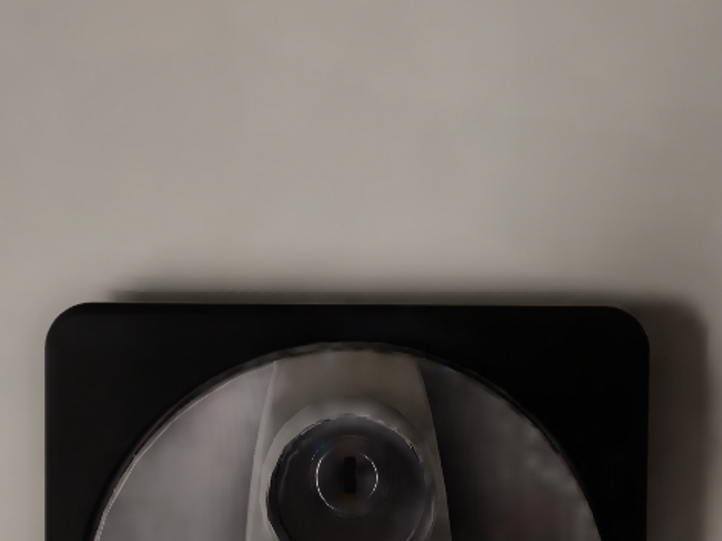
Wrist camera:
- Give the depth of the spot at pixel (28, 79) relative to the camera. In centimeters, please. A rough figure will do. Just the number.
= 10
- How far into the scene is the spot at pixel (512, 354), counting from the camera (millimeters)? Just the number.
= 94
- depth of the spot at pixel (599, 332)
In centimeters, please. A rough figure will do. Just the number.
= 9
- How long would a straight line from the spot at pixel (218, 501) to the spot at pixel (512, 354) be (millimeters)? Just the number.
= 48
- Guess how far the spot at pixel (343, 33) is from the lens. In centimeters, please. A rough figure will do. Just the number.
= 10
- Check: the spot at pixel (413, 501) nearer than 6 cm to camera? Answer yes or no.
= No.
